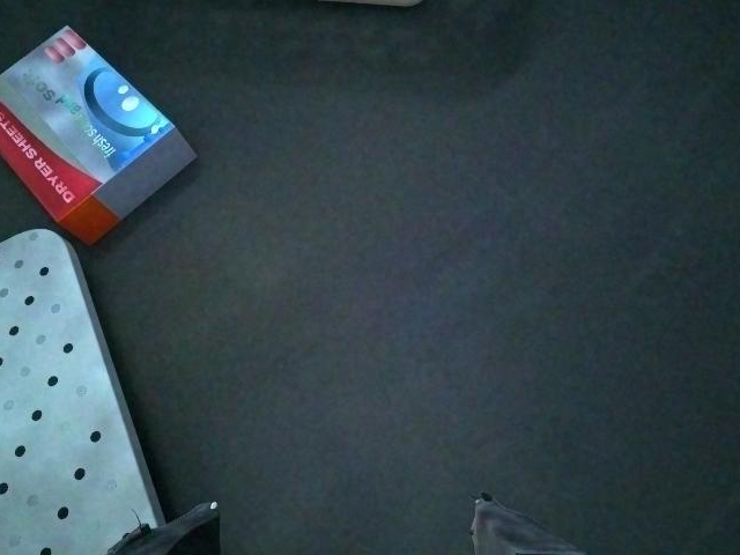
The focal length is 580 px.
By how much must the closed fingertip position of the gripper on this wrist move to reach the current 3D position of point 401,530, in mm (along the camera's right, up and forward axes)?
(19, -59, 124)

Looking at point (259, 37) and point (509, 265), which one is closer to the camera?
point (509, 265)

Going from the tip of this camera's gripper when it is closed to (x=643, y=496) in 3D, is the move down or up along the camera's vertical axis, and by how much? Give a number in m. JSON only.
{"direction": "down", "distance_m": 0.042}

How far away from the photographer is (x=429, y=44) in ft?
1.149

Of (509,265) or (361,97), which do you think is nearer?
(509,265)

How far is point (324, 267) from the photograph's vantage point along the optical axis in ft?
0.993

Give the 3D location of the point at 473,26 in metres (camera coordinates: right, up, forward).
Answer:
(0.063, 0.152, 0.351)

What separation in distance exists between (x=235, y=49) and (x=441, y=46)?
0.132m

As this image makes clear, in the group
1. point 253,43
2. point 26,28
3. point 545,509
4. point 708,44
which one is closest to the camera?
point 545,509

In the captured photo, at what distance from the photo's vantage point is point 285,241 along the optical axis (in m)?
0.313

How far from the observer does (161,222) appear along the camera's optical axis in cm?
33.1

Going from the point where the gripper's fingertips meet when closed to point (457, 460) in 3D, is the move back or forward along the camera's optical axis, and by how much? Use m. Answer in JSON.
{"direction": "forward", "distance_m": 0.131}

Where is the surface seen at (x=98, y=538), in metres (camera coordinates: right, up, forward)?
(-0.110, -0.105, 0.238)

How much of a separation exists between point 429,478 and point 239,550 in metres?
0.088

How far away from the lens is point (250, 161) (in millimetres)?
337

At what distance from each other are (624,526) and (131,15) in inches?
16.62

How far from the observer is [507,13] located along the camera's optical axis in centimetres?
35.0

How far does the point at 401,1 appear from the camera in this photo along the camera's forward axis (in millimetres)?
354

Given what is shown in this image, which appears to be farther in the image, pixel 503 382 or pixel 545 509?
pixel 503 382

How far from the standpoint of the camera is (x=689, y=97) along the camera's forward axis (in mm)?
307

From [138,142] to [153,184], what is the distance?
0.026 m

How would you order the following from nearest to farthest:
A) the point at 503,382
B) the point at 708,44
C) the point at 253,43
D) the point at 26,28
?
the point at 503,382
the point at 708,44
the point at 253,43
the point at 26,28

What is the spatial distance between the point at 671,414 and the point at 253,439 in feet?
0.612

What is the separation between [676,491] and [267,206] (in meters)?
0.239

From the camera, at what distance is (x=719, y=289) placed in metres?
0.265

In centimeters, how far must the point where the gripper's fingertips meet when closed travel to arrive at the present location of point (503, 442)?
14.7

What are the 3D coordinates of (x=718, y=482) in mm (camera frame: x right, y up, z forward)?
(143, -84, 235)
